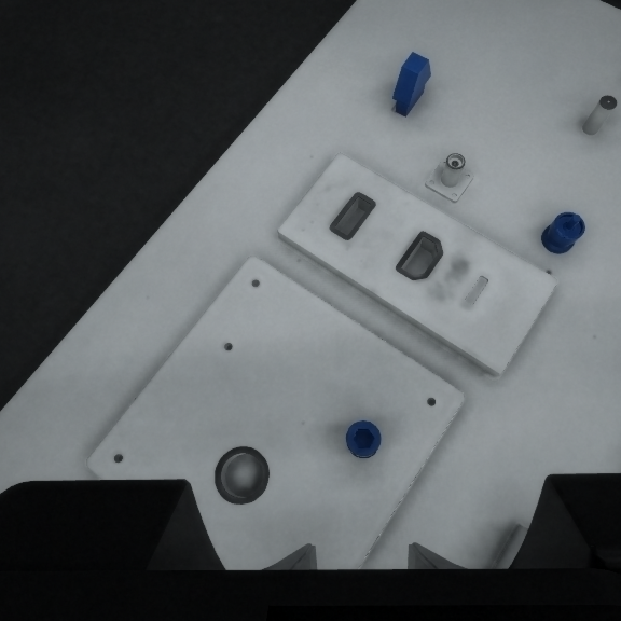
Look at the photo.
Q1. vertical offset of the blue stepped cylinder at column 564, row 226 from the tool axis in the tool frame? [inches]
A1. The up/down offset of the blue stepped cylinder at column 564, row 226 from the tool axis, in the end effector's frame, is 2.8 inches up.

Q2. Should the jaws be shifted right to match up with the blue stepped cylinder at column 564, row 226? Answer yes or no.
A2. Yes

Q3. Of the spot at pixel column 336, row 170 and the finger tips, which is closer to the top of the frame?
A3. The spot at pixel column 336, row 170 is nearer the top of the frame than the finger tips.

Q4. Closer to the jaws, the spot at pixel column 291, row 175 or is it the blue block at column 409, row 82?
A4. The spot at pixel column 291, row 175 is nearest.

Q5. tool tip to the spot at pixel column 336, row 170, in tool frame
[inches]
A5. To get to the spot at pixel column 336, row 170: 0.4 inches to the left, 3.5 inches up and 5.4 inches forward.

